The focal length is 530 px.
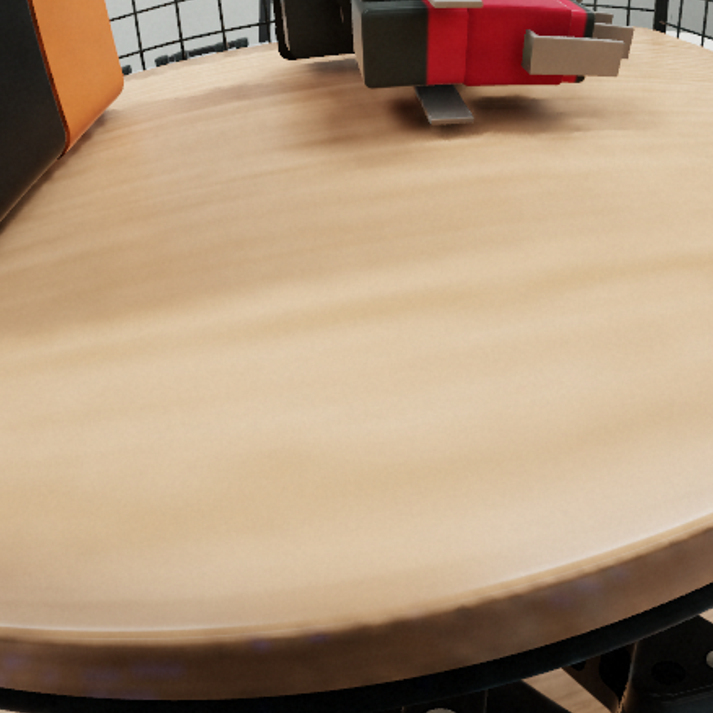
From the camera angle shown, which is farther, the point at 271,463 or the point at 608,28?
the point at 608,28

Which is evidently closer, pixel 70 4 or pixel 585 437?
pixel 585 437

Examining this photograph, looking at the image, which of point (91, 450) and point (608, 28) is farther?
point (608, 28)

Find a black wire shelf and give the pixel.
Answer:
(135,399)

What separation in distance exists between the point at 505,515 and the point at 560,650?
0.047 feet

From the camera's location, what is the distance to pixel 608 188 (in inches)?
1.71

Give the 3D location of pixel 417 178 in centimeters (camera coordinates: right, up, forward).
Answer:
(0.6, 1.7, 4.8)

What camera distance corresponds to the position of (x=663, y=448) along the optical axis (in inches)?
0.90

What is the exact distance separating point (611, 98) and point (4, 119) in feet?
0.276

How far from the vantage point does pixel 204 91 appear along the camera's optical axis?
0.294 feet

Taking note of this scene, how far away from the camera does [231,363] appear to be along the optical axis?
31mm

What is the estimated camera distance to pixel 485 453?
0.025 m

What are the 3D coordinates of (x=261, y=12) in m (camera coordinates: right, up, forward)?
(-0.267, 0.896, 1.163)

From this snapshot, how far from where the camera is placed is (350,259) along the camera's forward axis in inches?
1.51

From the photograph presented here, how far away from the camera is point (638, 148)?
0.050 meters

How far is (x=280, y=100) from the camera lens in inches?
2.99

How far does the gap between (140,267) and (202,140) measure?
1.26 inches
